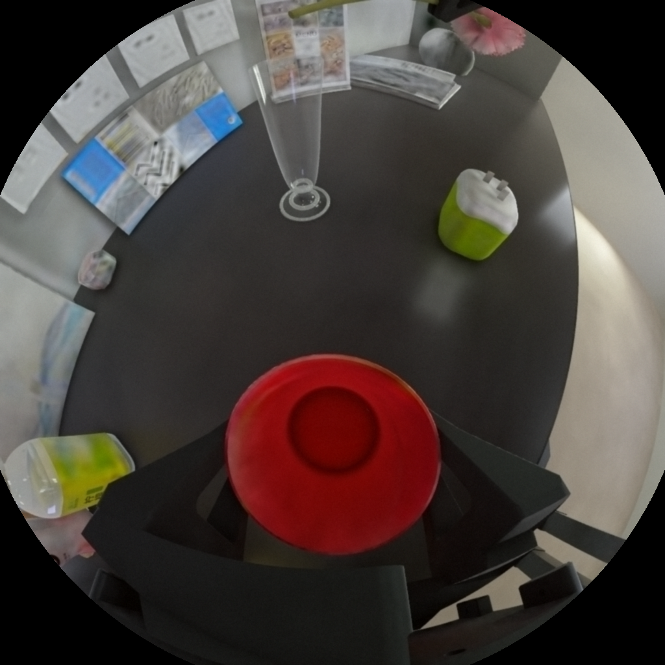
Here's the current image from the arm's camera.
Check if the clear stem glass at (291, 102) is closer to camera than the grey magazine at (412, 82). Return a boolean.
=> True
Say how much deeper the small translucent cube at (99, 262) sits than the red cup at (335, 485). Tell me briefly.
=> Roughly 6.6 cm.
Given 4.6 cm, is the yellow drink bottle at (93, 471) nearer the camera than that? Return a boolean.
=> False
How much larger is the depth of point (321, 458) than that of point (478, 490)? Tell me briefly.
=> Point (321, 458) is 10.2 cm farther back.
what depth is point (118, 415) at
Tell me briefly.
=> Point (118, 415) sits about 18.2 cm away.
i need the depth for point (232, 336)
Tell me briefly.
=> About 20.0 cm from the camera.
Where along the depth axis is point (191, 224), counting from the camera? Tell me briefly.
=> Estimated at 23.0 cm.
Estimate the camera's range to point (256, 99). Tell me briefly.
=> 30.2 cm or so.
